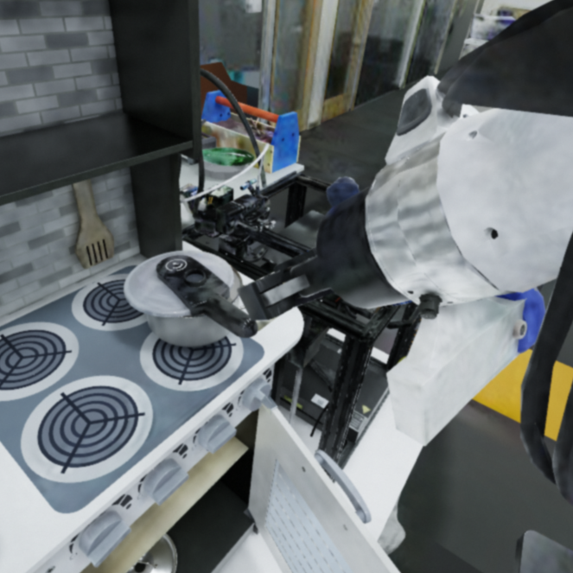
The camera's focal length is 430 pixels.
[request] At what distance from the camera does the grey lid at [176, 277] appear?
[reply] It's roughly 48.5 centimeters from the lens.
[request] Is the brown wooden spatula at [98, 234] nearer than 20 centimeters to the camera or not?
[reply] nope
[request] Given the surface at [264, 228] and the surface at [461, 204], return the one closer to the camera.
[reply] The surface at [461, 204] is nearer.
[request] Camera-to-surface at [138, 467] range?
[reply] Maybe 38.7 centimeters.
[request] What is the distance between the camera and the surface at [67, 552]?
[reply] The camera is 37.3 centimeters from the surface at [67, 552].
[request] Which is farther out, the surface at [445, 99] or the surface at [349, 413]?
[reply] Farther: the surface at [349, 413]
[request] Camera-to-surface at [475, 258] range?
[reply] 18.8 centimeters.
